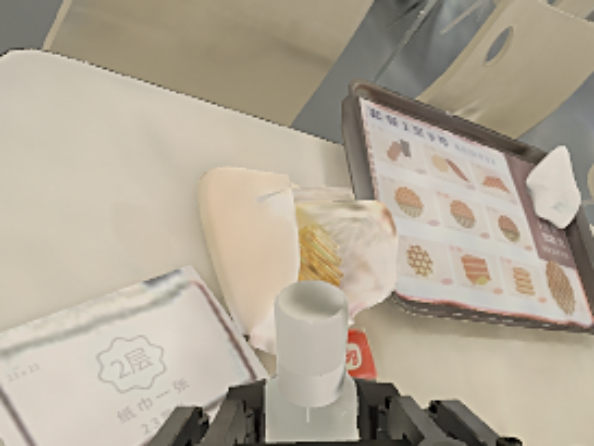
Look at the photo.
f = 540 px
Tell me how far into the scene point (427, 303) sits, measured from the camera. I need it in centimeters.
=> 55.5
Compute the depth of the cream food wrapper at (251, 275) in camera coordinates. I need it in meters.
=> 0.413
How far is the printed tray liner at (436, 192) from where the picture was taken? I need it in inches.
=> 25.6
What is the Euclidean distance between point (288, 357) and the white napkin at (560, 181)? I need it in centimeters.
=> 70.4
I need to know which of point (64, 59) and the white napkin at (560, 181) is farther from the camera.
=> white napkin at (560, 181)
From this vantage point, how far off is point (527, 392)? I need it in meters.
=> 0.581
